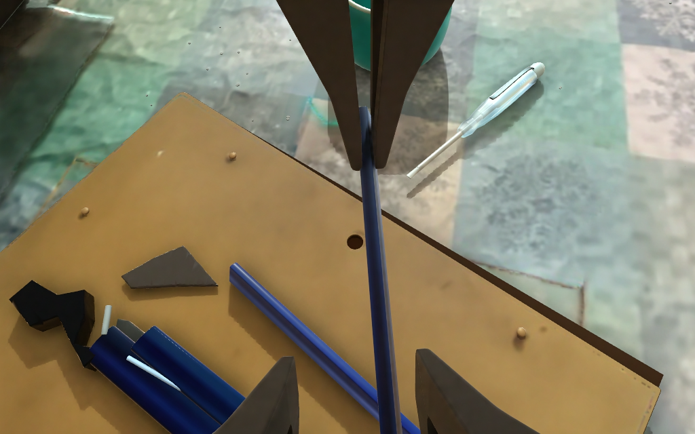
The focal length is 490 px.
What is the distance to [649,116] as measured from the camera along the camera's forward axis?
0.31 meters

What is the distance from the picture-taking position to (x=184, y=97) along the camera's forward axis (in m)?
0.29

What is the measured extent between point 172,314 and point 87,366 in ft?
0.13

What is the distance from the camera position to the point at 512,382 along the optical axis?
0.21m

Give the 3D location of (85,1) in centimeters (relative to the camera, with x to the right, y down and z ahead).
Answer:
(-19.7, -16.3, 37.3)

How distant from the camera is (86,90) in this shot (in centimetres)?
32.9

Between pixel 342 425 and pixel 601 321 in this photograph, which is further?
pixel 601 321

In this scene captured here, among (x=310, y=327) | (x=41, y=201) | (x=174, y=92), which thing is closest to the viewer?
(x=310, y=327)

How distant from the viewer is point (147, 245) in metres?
0.25

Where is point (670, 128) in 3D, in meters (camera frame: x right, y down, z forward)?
(0.198, -0.054, 0.303)

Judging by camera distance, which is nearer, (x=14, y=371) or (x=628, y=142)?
(x=14, y=371)

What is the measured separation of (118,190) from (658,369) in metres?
0.29

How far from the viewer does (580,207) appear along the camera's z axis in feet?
0.91

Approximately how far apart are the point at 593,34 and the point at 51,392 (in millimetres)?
384

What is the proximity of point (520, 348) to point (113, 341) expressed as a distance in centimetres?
17.9

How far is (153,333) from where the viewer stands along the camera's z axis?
8.53 inches

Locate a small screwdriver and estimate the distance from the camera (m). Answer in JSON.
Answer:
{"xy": [499, 101], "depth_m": 0.300}

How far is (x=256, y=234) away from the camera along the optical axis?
25.0 centimetres

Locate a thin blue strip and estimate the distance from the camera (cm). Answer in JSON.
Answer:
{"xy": [235, 278], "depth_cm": 23.1}
